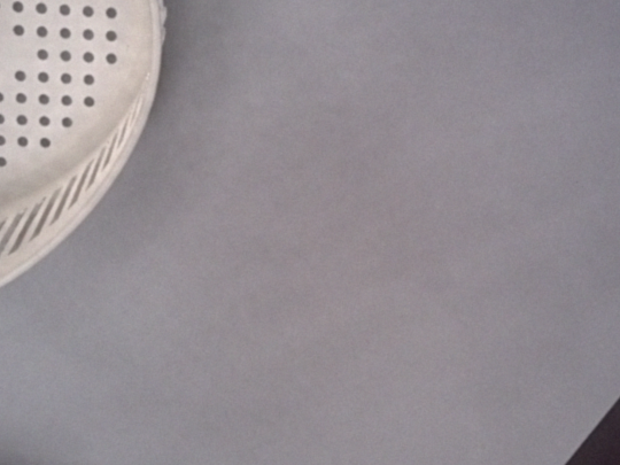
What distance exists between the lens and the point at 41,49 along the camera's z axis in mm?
329

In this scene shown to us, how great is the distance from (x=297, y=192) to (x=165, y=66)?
7.3 cm

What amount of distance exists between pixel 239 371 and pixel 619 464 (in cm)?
53.2

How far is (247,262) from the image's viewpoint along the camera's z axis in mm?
364

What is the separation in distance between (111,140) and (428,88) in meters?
0.129

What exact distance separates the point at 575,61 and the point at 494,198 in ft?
0.212

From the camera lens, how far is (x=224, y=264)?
364 millimetres

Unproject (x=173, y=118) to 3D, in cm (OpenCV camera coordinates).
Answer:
(-5.4, -4.5, 34.2)

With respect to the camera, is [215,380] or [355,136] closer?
[355,136]

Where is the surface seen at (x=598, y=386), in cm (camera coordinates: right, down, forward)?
(13.5, 7.2, 40.1)

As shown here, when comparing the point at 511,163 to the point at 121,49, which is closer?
the point at 121,49

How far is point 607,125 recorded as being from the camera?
36.1 centimetres

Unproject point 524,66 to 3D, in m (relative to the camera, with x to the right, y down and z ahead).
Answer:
(0.087, -0.068, 0.349)

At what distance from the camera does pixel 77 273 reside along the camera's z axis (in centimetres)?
35.9

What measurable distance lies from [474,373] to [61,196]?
203 millimetres

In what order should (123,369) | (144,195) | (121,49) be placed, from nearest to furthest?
(121,49) < (144,195) < (123,369)

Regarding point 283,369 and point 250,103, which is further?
point 283,369

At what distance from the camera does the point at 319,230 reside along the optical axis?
36.3 centimetres

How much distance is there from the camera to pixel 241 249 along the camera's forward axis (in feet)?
1.189

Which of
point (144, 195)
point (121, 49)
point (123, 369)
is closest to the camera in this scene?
point (121, 49)

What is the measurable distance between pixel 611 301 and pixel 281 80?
179mm

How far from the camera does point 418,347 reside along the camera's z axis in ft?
1.264

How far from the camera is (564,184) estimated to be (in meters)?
0.367
